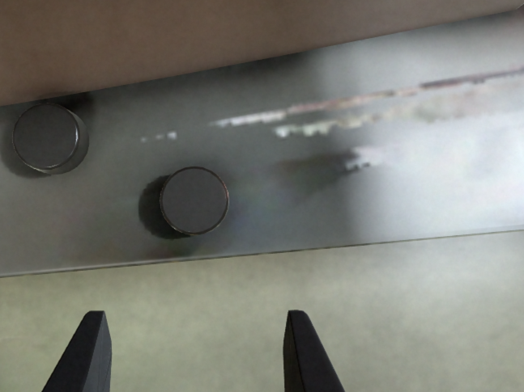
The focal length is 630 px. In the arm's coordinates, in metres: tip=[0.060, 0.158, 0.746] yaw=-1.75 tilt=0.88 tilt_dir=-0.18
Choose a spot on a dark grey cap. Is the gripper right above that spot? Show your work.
Dark grey cap: at (62, 140)
Going straight down, the gripper lands at: (214, 237)
Error right in the picture: about -0.034 m
Error up in the picture: about 0.041 m
Picture right, in the arm's axes = (cos(yaw), sin(yaw)) = (cos(-1.75), sin(-1.75)) = (-0.178, -0.984)
Picture up, in the arm's axes = (-sin(yaw), cos(yaw)) = (0.984, -0.178)
Move = error right * picture right + error up * picture up = -0.034 * (-0.178, -0.984) + 0.041 * (0.984, -0.178) = (0.046, 0.026) m
Target = tip + move = (0.060, 0.158) + (0.046, 0.026) = (0.106, 0.184) m
Length of the move = sqrt(0.046^2 + 0.026^2) = 0.053 m
Lined up (within 0.02 m)? 0.053 >= 0.02, so no
